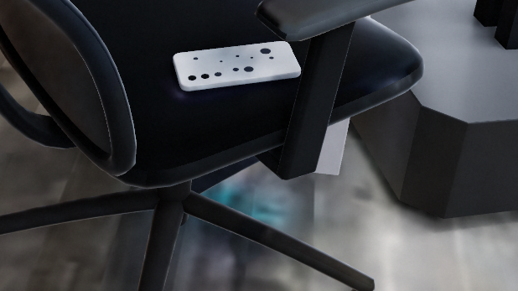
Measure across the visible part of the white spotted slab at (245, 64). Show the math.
Real span ≈ 16.3 cm
Endpoints: (176, 73), (295, 58)
Span in the image = sqrt((295 - 176)^2 + (73 - 58)^2) = 120 px
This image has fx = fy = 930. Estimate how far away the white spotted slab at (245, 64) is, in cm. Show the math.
Distance from the camera = focal length * real span / span in the image = 930 * 16.3 / 120 = 126.3 cm
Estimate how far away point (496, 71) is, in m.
1.758
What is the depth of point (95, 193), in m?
1.656
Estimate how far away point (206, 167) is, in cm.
111.7
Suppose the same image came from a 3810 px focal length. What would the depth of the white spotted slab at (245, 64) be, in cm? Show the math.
Distance from the camera = focal length * real span / span in the image = 3810 * 16.3 / 120 = 517.5 cm
